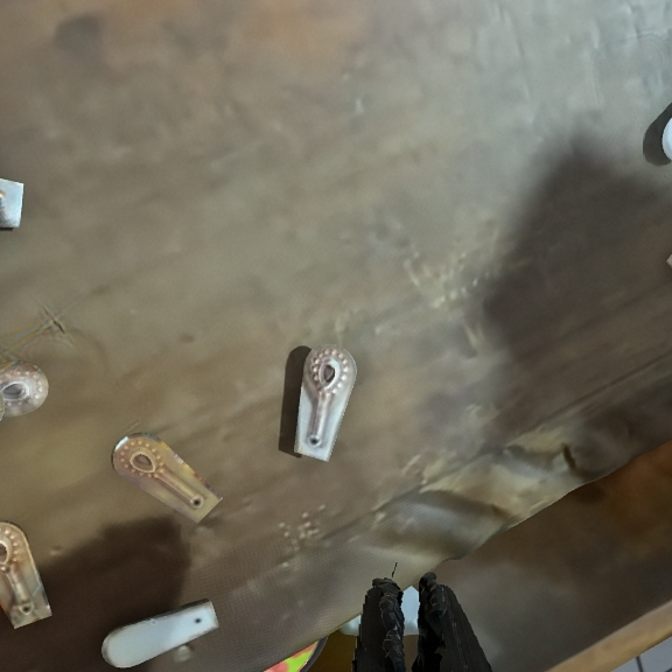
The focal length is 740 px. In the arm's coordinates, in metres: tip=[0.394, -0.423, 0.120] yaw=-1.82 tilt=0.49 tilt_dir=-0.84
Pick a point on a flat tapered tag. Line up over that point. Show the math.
Flat tapered tag: at (145, 637)
Going straight down, the gripper lands at: (310, 440)
Gap right in the picture: about -0.040 m
Gap up in the picture: about -0.049 m
Picture right, in the arm's axes = (cos(yaw), sin(yaw)) = (cos(-1.82), sin(-1.82)) = (-0.247, -0.969)
Picture up, in the arm's axes = (-sin(yaw), cos(yaw)) = (0.969, -0.247)
Move = gap right * picture right + gap up * picture up = -0.040 * (-0.247, -0.969) + (-0.049) * (0.969, -0.247) = (-0.038, 0.051) m
Goal = tip + move = (0.394, -0.423) + (-0.038, 0.051) = (0.356, -0.372) m
Distance to move = sqrt((-0.038)^2 + 0.051^2) = 0.064 m
Lined up before the move (within 0.02 m)? 0.064 >= 0.02, so no
